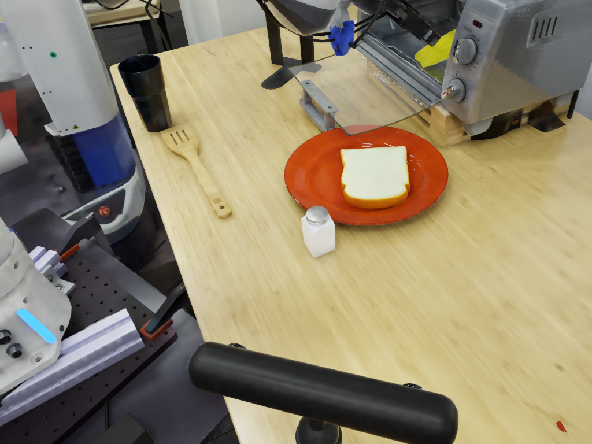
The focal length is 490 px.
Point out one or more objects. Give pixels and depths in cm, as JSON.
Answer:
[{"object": "black cup", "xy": [148, 84], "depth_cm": 88.2}, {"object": "wooden spatula", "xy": [185, 151], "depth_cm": 88.8}, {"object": "white bread slice", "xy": [387, 174], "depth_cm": 76.6}, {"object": "white shaker", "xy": [320, 241], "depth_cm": 66.6}]

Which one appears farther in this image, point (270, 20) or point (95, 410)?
point (270, 20)

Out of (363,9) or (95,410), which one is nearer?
(95,410)

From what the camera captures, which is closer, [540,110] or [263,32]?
[540,110]

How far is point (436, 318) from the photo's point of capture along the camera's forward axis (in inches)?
23.45

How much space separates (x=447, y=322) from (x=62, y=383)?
1.636 feet

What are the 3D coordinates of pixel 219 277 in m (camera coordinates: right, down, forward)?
(-0.105, 0.076, 0.672)

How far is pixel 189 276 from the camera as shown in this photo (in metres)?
0.679

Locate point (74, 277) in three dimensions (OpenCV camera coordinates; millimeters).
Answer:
(-361, 91, 802)

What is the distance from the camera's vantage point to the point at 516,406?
51.0 cm

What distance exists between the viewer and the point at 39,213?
95.4cm

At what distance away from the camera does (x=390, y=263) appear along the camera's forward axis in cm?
66.6

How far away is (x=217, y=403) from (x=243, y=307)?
0.130 m

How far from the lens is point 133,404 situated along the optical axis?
25.39 inches

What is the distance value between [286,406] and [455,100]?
2.004ft

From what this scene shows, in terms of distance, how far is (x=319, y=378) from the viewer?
0.304 m

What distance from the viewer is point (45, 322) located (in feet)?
2.061

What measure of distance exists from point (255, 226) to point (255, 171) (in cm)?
13.8
